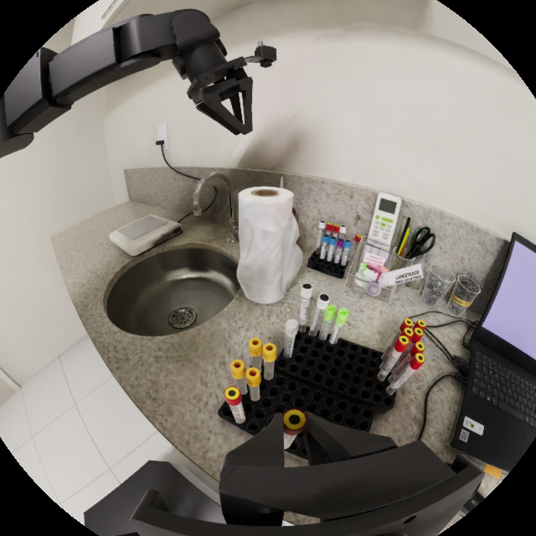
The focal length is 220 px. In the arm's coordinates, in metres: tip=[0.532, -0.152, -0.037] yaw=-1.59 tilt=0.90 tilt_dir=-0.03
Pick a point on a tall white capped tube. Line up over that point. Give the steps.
Tall white capped tube: pixel (321, 304)
Where the gripper would land: (287, 431)
Gap right in the picture ≈ 0.055 m
Gap up in the picture ≈ 0.162 m
Picture right, in the arm's axes = (cos(yaw), sin(yaw)) = (cos(-1.59), sin(-1.59)) = (-0.019, -1.000)
Picture up, in the arm's axes = (-sin(yaw), cos(yaw)) = (1.000, -0.019)
Move = gap right × picture right + gap up × picture up = 0.055 × (-0.019, -1.000) + 0.162 × (1.000, -0.019) = (0.161, -0.058) m
New position = tip + move = (0.532, -0.152) + (0.161, -0.058) = (0.693, -0.210) m
Length of the move = √(0.161² + (-0.058)²) = 0.171 m
Lined up before the move (within 0.02 m)? 0.171 ≥ 0.02, so no
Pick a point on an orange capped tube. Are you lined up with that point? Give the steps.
Orange capped tube: pixel (270, 353)
Where the gripper would land: (287, 431)
Gap right in the picture ≈ -0.012 m
Gap up in the picture ≈ 0.093 m
Picture right, in the arm's axes = (cos(yaw), sin(yaw)) = (cos(-1.59), sin(-1.59)) = (-0.019, -1.000)
Picture up, in the arm's axes = (-sin(yaw), cos(yaw)) = (1.000, -0.019)
Move = gap right × picture right + gap up × picture up = -0.012 × (-0.019, -1.000) + 0.093 × (1.000, -0.019) = (0.093, 0.010) m
New position = tip + move = (0.532, -0.152) + (0.093, 0.010) = (0.625, -0.142) m
Length of the move = √(0.093² + 0.010²) = 0.094 m
Lined up (within 0.02 m)? 0.094 ≥ 0.02, so no
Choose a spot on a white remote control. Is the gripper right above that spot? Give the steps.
White remote control: pixel (389, 208)
Where the gripper would land: (287, 431)
Gap right in the picture ≈ 0.240 m
Gap up in the picture ≈ 0.360 m
Picture right, in the arm's axes = (cos(yaw), sin(yaw)) = (cos(-1.59), sin(-1.59)) = (-0.019, -1.000)
Picture up, in the arm's axes = (-sin(yaw), cos(yaw)) = (1.000, -0.019)
Move = gap right × picture right + gap up × picture up = 0.240 × (-0.019, -1.000) + 0.360 × (1.000, -0.019) = (0.355, -0.247) m
New position = tip + move = (0.532, -0.152) + (0.355, -0.247) = (0.887, -0.399) m
Length of the move = √(0.355² + (-0.247)²) = 0.432 m
Lined up (within 0.02 m)? 0.432 ≥ 0.02, so no
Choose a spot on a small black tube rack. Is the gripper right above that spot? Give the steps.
Small black tube rack: pixel (337, 267)
Where the gripper would land: (287, 431)
Gap right in the picture ≈ 0.145 m
Gap up in the picture ≈ 0.362 m
Picture right, in the arm's axes = (cos(yaw), sin(yaw)) = (cos(-1.59), sin(-1.59)) = (-0.019, -1.000)
Picture up, in the arm's axes = (-sin(yaw), cos(yaw)) = (1.000, -0.019)
Move = gap right × picture right + gap up × picture up = 0.145 × (-0.019, -1.000) + 0.362 × (1.000, -0.019) = (0.359, -0.152) m
New position = tip + move = (0.532, -0.152) + (0.359, -0.152) = (0.891, -0.304) m
Length of the move = √(0.359² + (-0.152)²) = 0.390 m
Lined up (within 0.02 m)? 0.390 ≥ 0.02, so no
